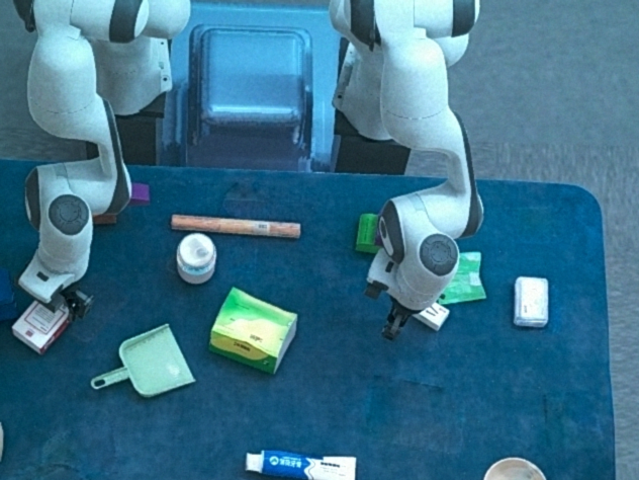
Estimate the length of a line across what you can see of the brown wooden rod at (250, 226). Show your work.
True span ≈ 24.2 cm
Edge pixels: (172, 221), (300, 230)
Span in pixels = sqrt((300 - 172)^2 + (230 - 221)^2) = 128 px
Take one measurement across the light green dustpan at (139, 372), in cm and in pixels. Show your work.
True span ≈ 11.2 cm
Edge pixels: (126, 341), (149, 396)
Span in pixels = sqrt((149 - 126)^2 + (396 - 341)^2) = 60 px
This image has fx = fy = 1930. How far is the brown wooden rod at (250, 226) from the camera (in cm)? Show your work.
Distance = focal length * true span / span in pixels = 1930 * 24.2 / 128 = 364.9 cm
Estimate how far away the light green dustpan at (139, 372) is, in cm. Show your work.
Distance = focal length * true span / span in pixels = 1930 * 11.2 / 60 = 360.3 cm
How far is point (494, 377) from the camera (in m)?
3.623
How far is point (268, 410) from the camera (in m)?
3.551
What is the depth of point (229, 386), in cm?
355.9
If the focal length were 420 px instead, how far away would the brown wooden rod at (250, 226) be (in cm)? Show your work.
Distance = focal length * true span / span in pixels = 420 * 24.2 / 128 = 79.4 cm
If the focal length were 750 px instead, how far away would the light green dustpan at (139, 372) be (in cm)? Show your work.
Distance = focal length * true span / span in pixels = 750 * 11.2 / 60 = 140.0 cm
